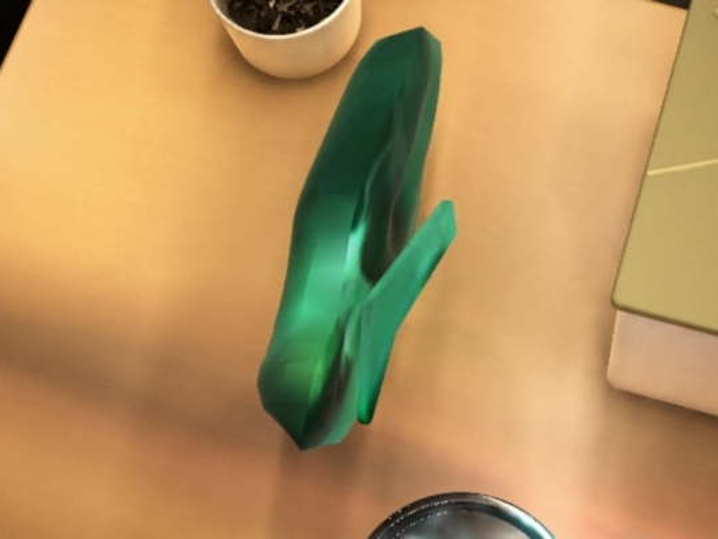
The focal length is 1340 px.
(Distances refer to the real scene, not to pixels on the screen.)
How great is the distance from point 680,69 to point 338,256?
15.0 centimetres

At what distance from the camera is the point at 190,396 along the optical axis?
25.73 inches

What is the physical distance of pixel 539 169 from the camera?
2.204 ft

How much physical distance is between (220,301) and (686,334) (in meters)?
0.250

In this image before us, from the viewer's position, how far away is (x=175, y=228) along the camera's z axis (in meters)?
0.681

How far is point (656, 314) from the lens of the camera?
487 millimetres

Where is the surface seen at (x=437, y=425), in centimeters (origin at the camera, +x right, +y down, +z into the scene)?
(3.7, 7.4, 63.7)

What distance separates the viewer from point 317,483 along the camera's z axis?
63.5cm

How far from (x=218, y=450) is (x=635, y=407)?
19.9 cm

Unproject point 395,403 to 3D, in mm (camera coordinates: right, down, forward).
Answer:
(17, 64, 643)

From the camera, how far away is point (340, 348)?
1.685 feet

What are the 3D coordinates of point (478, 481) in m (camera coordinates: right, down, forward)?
(0.056, 0.099, 0.627)

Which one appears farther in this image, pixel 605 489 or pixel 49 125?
pixel 49 125

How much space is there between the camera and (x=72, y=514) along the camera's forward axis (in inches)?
25.26

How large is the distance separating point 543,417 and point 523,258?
80mm

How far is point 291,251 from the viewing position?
0.548 m

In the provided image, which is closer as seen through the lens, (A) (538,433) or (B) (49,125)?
(A) (538,433)

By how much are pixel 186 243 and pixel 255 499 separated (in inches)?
5.32

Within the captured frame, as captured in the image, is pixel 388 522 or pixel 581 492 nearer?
pixel 388 522

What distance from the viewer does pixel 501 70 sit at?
2.265 ft

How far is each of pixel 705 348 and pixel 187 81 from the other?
319mm

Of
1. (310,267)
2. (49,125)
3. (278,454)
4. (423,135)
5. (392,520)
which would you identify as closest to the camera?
(392,520)

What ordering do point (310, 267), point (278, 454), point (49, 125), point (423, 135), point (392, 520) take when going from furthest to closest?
1. point (49, 125)
2. point (278, 454)
3. point (423, 135)
4. point (310, 267)
5. point (392, 520)
